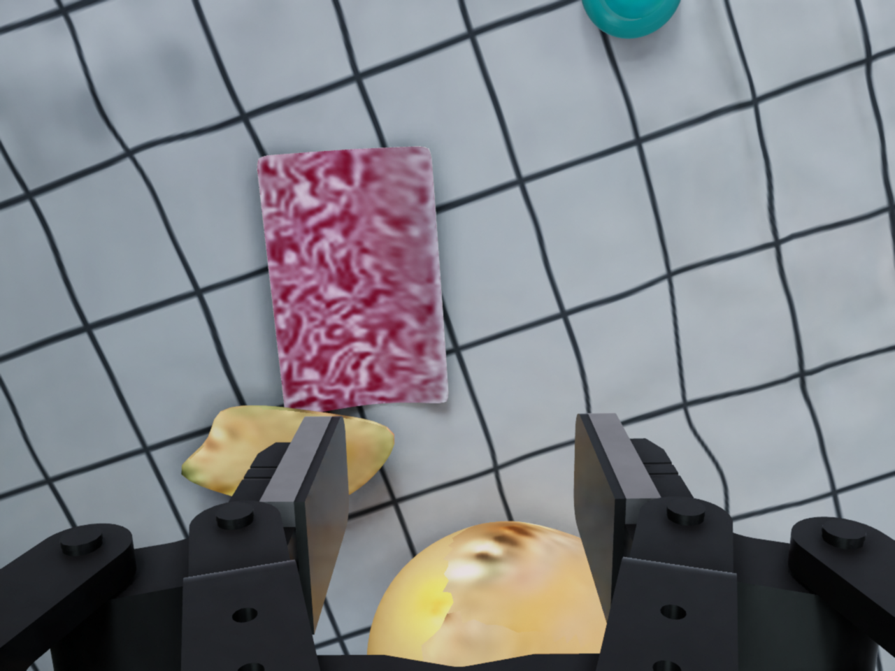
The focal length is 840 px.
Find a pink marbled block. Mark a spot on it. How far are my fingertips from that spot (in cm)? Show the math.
Where the fingertips would meet: at (460, 474), depth ≈ 15.3 cm
Pink marbled block: at (364, 338), depth ≈ 28.4 cm
Forward = object depth − fingertip depth = 28.4 − 15.3 = 13.1 cm
Right of the fingertips ≈ -3.0 cm
Down from the fingertips ≈ -2.4 cm
Straight-line distance = √(forward² + right² + down²) = √(13.1² + (-3.0)² + (-2.4)²) = 13.7 cm
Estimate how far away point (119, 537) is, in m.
0.109
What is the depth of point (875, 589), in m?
0.094
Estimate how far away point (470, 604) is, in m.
0.243
